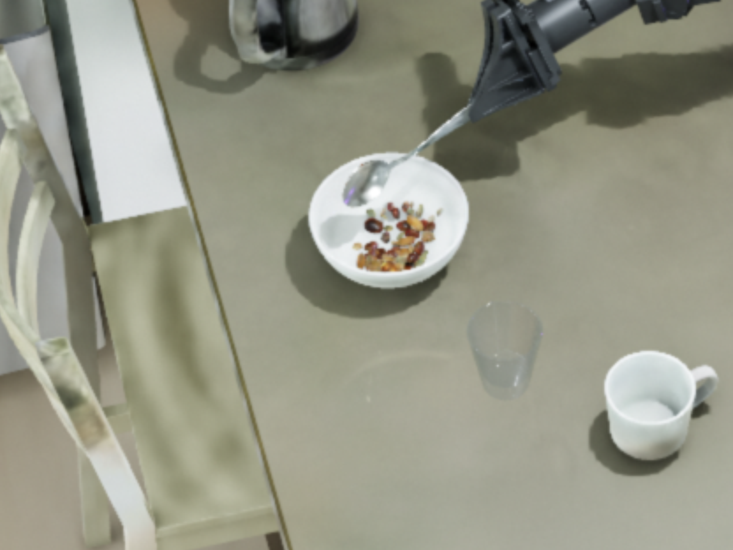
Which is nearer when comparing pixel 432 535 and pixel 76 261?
pixel 432 535

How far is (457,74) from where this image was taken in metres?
3.778

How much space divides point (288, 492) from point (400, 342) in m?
0.214

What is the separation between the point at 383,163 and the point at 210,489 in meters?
0.480

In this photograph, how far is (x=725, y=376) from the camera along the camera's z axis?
138.20 inches

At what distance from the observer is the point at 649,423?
3.385 metres

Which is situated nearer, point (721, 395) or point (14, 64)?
point (721, 395)

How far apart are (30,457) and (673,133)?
1.248 metres

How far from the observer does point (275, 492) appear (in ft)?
11.306

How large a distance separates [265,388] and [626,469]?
37.7 cm

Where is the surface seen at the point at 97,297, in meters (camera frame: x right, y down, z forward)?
(-0.352, 0.029, 4.576)

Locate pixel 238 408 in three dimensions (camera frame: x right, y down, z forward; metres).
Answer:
(-0.142, 0.148, 3.882)

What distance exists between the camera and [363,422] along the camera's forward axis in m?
3.495

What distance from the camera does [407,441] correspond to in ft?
11.409

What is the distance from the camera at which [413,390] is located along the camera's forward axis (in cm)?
351.7

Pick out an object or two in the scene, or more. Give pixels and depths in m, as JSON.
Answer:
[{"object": "white mug", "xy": [649, 406], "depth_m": 3.483}, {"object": "white bowl", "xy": [335, 221], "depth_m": 3.616}, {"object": "chair", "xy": [180, 457], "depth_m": 3.845}, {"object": "clear glass", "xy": [506, 372], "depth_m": 3.448}, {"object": "silver spoon", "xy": [360, 184], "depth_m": 3.544}]

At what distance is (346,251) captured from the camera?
3.598 meters

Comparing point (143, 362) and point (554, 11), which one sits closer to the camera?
point (554, 11)
